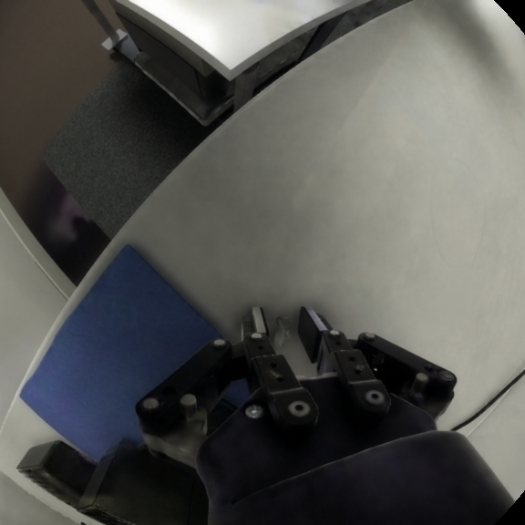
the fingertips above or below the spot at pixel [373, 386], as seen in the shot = above
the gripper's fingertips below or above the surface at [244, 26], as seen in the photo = below
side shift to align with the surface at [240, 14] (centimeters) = left: 2
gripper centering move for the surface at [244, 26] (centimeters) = left: 2; up: 33
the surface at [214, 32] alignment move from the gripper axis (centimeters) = left: 6; up: 32
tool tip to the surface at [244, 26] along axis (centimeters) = 14
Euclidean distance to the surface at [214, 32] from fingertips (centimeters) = 35
